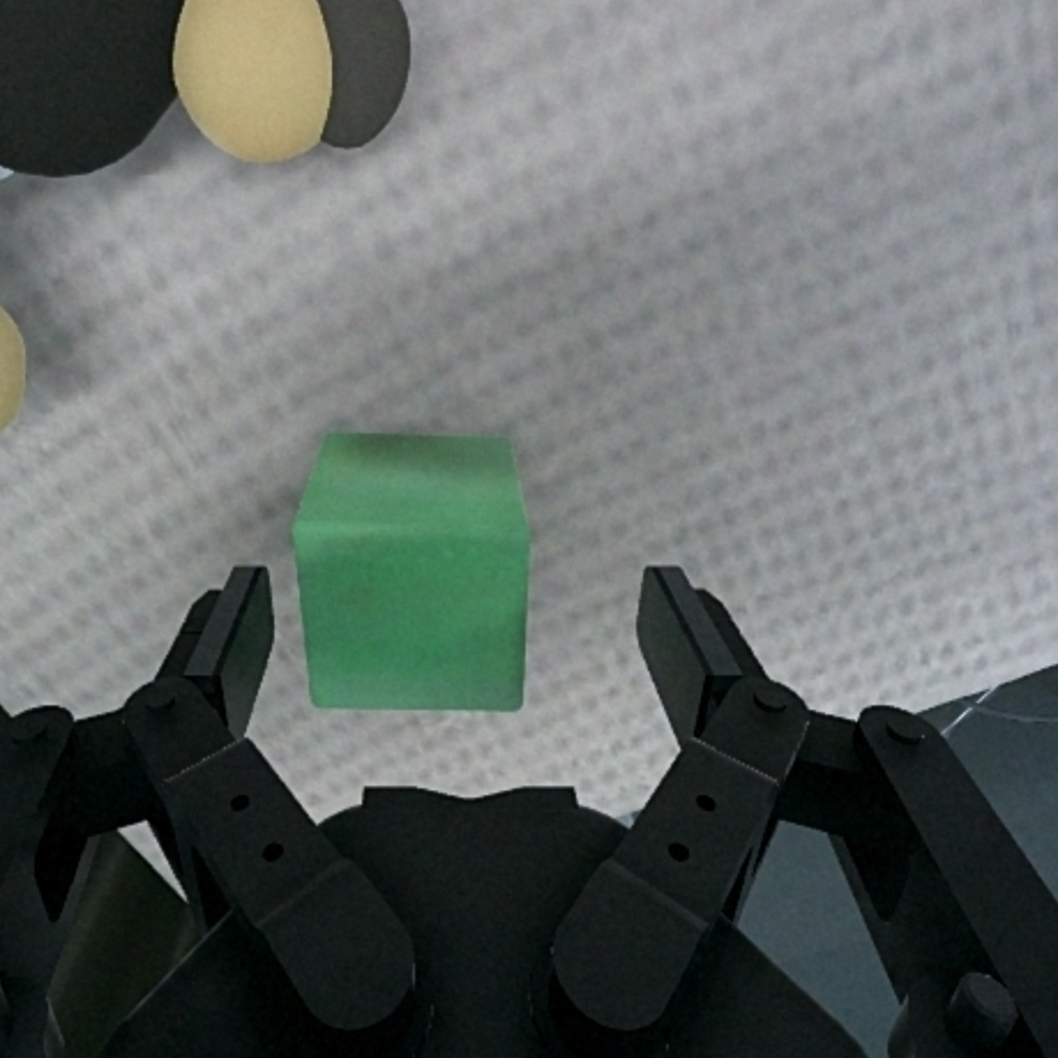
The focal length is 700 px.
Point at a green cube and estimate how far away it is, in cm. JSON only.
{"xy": [436, 556], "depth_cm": 15.6}
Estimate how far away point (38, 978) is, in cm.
9.5
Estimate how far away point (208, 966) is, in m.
0.079
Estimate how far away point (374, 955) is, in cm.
7.2
